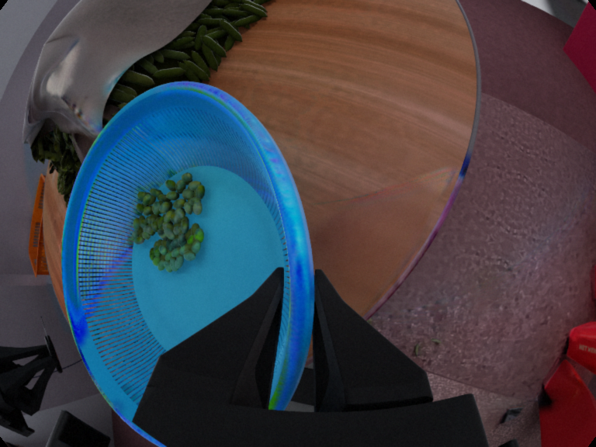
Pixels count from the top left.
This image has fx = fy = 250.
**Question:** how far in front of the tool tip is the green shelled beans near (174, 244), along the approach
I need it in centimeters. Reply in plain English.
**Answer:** The green shelled beans near (174, 244) lie ahead of the gripper tips, along the gripper axis, by 9.2 centimetres.

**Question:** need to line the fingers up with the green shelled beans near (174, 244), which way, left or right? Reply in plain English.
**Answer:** The green shelled beans near (174, 244) are positioned to the gripper's left.

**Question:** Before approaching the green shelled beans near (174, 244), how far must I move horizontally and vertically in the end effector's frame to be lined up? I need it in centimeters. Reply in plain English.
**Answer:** To line the gripper up with the green shelled beans near (174, 244) in its own frame, it should move 12.6 centimetres left and 4.9 centimetres down.

